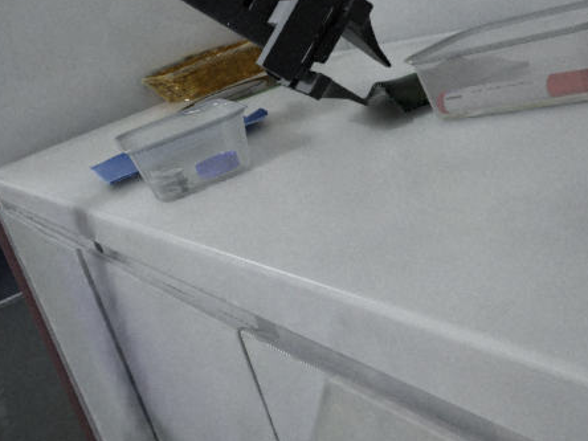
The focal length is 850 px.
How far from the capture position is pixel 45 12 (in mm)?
1521

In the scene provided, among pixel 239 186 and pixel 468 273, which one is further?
pixel 239 186

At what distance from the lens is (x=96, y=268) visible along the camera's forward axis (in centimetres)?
92.3

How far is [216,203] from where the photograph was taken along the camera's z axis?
66.2 cm

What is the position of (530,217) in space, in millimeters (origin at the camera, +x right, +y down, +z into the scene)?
(112, -1, 407)

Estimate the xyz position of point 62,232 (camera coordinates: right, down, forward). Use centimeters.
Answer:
(-31.6, 1.6, 115.0)

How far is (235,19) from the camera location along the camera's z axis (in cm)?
68.9

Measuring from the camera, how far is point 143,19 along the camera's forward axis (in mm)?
1605

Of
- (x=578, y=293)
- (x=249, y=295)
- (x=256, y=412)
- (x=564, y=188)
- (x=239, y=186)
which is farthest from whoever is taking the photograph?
(x=239, y=186)

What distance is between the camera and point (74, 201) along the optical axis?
89.6 centimetres

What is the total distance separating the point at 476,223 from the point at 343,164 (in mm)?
228

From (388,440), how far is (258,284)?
11.6cm

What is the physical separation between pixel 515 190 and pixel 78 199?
56.9cm

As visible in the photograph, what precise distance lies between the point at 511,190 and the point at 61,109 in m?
1.24

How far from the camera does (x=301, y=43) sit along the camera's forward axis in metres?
0.63

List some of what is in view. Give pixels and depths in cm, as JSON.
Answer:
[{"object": "clear container", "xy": [582, 33], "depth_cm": 55.7}, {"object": "white cabinet door", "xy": [44, 258], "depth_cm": 122.6}, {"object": "brown wicker basket", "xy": [229, 58], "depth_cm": 152.2}]

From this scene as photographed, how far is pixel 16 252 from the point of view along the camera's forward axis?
5.038 feet

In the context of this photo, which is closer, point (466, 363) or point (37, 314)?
point (466, 363)
